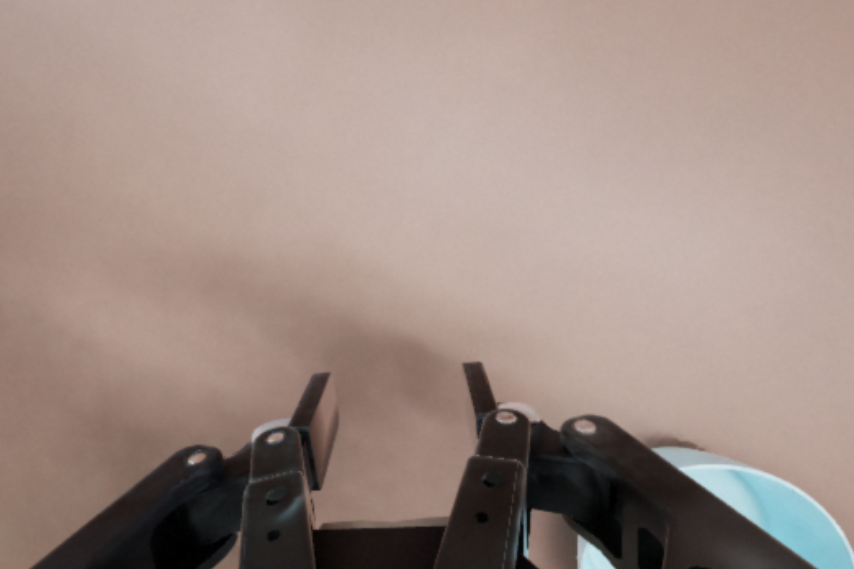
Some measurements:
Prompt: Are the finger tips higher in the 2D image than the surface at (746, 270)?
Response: No.

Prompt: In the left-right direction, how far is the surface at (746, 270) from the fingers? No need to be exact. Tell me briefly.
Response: 18 cm to the right to line up with the surface at (746, 270).

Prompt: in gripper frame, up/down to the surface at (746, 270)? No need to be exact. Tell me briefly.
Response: That's 3 cm up, gripper frame.

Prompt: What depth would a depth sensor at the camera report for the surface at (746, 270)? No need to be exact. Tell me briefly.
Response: It's roughly 23 cm from the lens.

